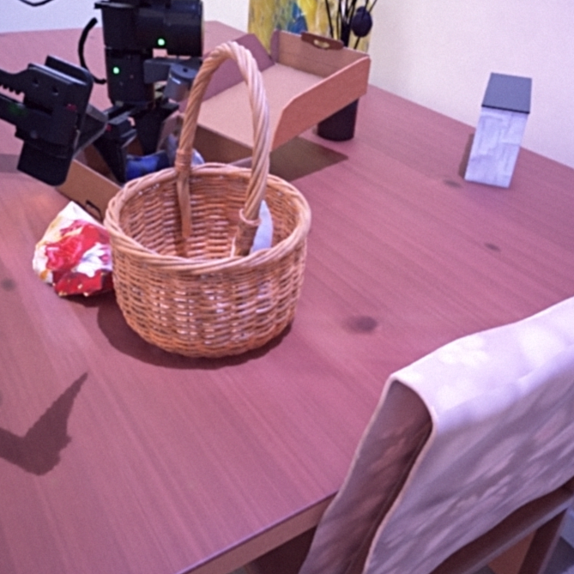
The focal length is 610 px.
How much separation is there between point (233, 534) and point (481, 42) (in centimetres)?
103.6

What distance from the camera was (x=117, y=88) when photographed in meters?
0.712

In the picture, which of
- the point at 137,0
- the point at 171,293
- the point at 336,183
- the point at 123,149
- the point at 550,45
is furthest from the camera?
the point at 550,45

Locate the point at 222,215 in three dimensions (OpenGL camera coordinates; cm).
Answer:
(-6.6, 7.3, -62.7)

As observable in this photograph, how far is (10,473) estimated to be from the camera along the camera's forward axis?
16.59 inches

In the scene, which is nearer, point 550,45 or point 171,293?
point 171,293

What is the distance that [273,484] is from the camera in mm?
428

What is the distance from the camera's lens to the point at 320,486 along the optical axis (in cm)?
42.9

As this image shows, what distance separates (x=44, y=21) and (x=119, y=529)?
249.8 cm

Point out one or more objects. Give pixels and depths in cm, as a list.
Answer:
- woven basket (157, 294): 48.2 cm
- dark oval ornament (365, 26): 89.3 cm

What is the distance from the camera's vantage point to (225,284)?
474 mm

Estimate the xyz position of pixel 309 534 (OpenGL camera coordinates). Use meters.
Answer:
(0.027, -0.297, -0.742)

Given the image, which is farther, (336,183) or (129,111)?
(336,183)

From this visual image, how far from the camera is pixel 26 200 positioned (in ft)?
2.486

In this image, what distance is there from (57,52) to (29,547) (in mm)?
1250

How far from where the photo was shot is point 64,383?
49.7 cm

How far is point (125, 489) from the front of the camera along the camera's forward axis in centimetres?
41.7

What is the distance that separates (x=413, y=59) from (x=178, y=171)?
87.3 centimetres
